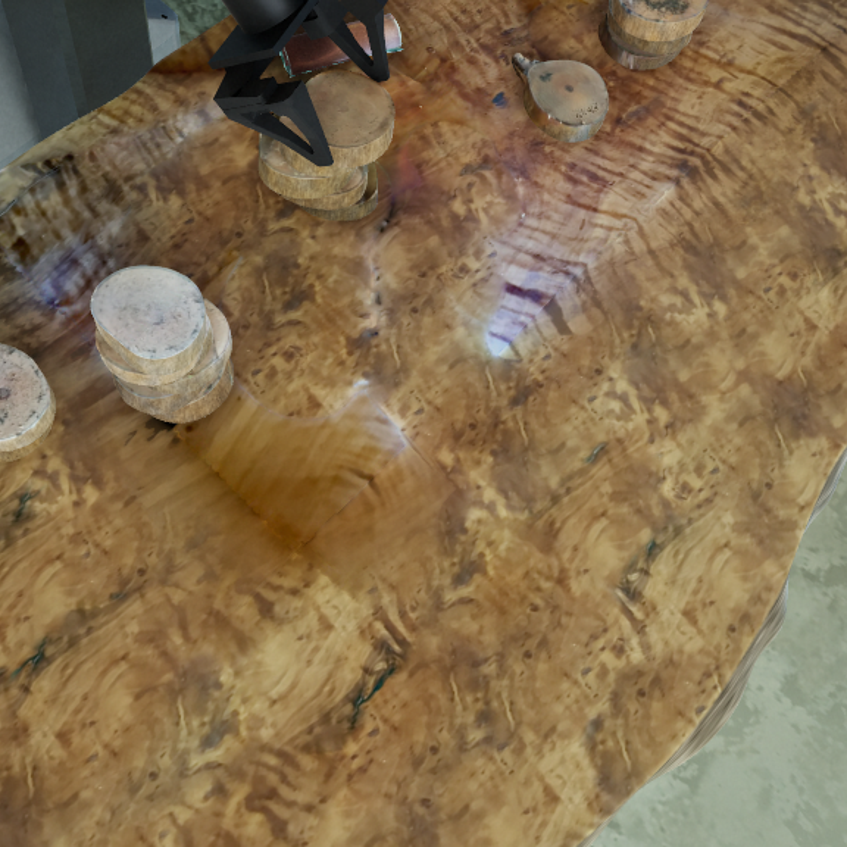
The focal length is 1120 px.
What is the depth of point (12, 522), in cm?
77.3
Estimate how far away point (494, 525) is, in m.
0.798
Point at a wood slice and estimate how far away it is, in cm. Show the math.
Pixel: (147, 309)
Endpoints: (111, 273), (195, 357)
Apparent size = √((195 - 111)² + (357 - 273)²) = 119 px
Physical size ≈ 7.8 cm
Distance from the camera = focal length · physical size / apparent size = 1120 · 7.8 / 119 = 73.4 cm
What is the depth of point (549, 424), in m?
0.835
